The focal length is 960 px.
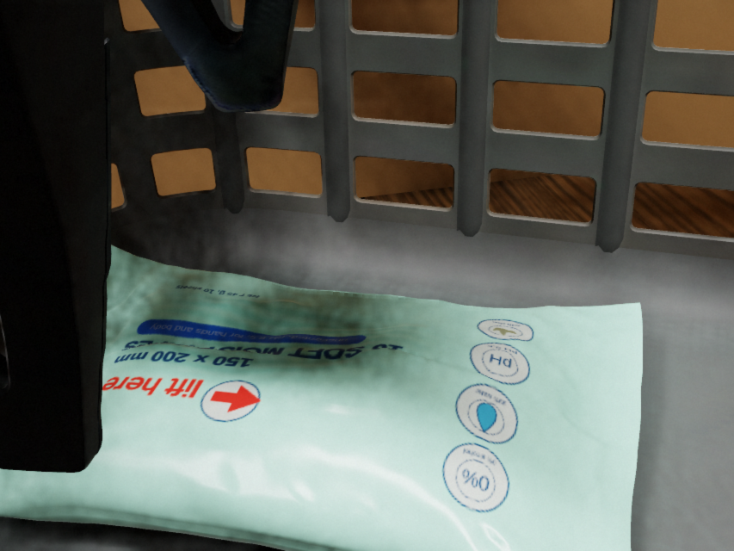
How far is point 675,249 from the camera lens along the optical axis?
0.782ft

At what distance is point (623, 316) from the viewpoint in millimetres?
215

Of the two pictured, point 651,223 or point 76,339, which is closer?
point 76,339

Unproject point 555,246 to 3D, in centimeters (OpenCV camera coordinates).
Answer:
(4.8, -0.7, 24.7)

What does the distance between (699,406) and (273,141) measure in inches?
4.98

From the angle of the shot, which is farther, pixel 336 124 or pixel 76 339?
pixel 336 124

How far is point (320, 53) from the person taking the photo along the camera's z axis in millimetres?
243

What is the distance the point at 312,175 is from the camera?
0.35 meters

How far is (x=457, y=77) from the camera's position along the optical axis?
0.24 m

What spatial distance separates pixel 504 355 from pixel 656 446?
0.137 ft

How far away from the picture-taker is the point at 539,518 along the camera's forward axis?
0.17 m

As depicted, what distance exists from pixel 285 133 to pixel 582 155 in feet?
0.26

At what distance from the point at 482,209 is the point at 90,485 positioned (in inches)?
4.84

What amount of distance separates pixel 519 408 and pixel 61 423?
0.294 ft

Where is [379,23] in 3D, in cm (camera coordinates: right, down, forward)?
(0.4, -8.6, 32.8)

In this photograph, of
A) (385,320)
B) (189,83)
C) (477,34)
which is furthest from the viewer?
(189,83)

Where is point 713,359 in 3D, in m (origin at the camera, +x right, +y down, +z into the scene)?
(0.081, 0.020, 0.226)

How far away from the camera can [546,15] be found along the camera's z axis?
0.34 m

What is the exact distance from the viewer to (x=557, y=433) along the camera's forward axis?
18.1 cm

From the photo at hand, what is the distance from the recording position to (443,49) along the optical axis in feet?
0.77

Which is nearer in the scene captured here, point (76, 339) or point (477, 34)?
point (76, 339)

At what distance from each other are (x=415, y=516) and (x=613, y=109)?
11.4 cm

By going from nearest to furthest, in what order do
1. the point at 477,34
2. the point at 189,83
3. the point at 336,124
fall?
the point at 477,34, the point at 336,124, the point at 189,83
